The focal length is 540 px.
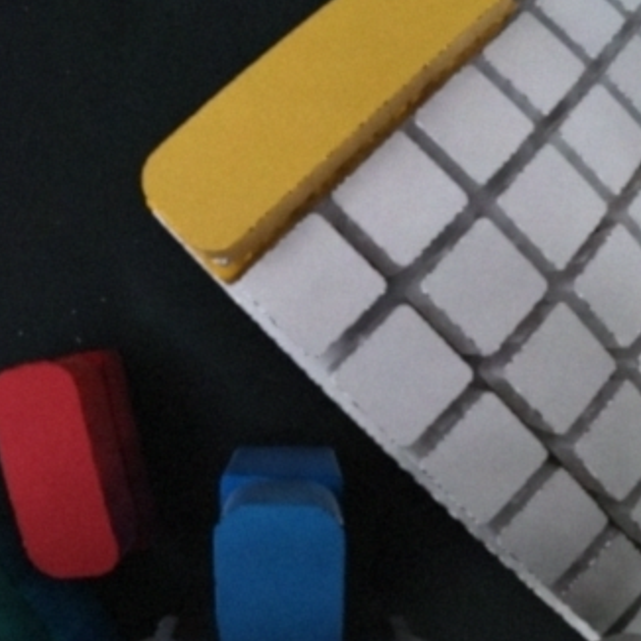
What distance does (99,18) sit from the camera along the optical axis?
0.171 meters

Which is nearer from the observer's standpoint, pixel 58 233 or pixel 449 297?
pixel 449 297

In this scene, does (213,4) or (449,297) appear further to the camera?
(213,4)

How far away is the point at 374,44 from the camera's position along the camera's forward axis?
0.382 ft

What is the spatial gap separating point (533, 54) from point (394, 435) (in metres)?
0.116

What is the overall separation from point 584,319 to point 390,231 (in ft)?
0.216

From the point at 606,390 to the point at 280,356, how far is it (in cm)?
10.2

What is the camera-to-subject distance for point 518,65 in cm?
13.7

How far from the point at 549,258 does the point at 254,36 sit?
0.128 metres

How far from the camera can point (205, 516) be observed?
0.552 feet

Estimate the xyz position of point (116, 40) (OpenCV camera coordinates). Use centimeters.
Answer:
(-7.6, -10.4, 17.1)

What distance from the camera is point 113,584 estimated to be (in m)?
0.165

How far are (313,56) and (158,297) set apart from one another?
0.093 m

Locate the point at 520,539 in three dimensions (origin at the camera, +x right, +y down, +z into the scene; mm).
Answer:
(54, 60, 131)

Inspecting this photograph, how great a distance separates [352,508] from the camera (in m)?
0.171

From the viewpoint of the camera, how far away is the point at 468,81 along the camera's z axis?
13.5 cm

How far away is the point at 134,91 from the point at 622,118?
6.53 inches

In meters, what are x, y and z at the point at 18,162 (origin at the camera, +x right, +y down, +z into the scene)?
(-0.110, -0.056, 0.167)

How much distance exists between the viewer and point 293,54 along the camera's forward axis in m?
0.115

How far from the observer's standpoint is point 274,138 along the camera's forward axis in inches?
4.49
